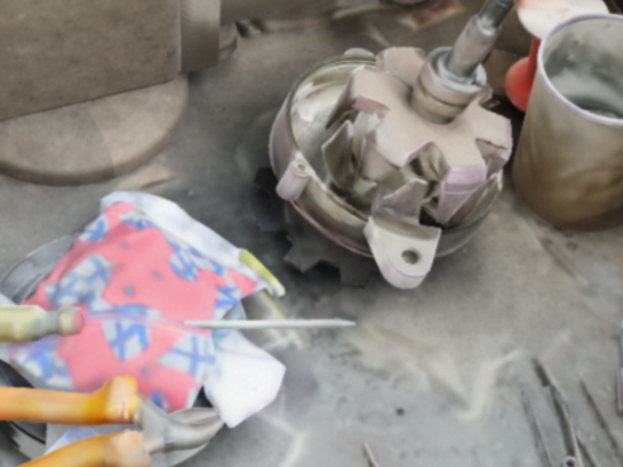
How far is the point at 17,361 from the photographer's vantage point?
0.891 meters

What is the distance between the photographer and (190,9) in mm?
1021

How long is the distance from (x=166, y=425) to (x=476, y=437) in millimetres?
178

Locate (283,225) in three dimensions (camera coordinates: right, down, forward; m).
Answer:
(-0.016, -0.004, 0.999)

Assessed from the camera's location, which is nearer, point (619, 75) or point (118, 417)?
point (118, 417)

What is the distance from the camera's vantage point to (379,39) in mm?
1123

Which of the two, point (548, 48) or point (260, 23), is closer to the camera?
point (548, 48)

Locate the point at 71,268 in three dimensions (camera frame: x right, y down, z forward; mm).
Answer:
(-128, 19, 924)

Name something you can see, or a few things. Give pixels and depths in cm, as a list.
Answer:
- yellow handled screwdriver (1,322): 88.8 cm
- alternator rotor (429,157): 93.2 cm
- open metal can (564,167): 99.1 cm

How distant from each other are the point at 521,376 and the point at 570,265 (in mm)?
87

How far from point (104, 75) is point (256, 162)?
106 millimetres

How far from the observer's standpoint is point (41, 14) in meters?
0.973

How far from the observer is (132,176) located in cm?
103.9

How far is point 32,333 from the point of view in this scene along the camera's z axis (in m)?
0.891

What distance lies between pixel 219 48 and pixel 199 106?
42mm

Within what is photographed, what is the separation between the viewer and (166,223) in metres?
0.965

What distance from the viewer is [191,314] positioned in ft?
3.005

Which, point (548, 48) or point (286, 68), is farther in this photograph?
point (286, 68)
